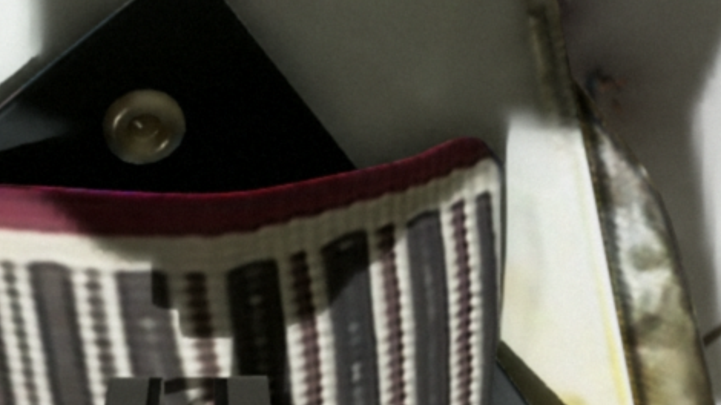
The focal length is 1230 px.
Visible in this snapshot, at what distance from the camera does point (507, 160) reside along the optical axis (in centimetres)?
21.7

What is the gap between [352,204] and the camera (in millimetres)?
189

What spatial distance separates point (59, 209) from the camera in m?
0.181

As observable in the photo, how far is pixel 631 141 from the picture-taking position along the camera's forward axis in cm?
45.5

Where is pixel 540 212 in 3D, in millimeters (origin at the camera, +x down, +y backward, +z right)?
(2, -221, 31)

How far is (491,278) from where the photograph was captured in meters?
0.211

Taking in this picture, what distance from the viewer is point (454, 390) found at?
0.214m

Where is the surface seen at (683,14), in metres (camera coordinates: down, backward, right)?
(-0.063, -0.442, 0.108)

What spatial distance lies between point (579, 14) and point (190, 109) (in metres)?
0.263

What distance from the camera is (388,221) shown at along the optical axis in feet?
0.638

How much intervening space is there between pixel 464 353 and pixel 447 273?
0.017 metres

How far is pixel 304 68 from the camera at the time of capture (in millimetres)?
206

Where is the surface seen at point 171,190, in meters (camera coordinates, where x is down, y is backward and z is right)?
(-0.002, -0.205, -0.032)

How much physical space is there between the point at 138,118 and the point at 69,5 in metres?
0.022

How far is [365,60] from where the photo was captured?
207mm
